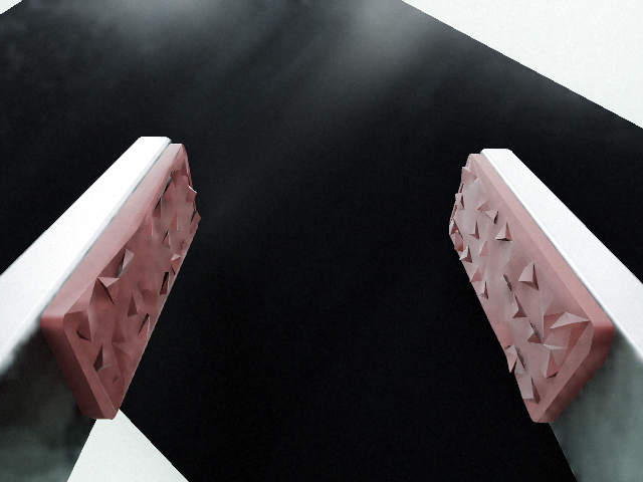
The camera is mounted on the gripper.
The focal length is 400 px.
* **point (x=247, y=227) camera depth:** 0.09m
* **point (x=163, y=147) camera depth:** 0.06m
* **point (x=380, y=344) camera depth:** 0.08m
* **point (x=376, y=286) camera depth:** 0.08m
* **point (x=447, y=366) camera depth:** 0.07m
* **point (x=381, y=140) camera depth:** 0.10m
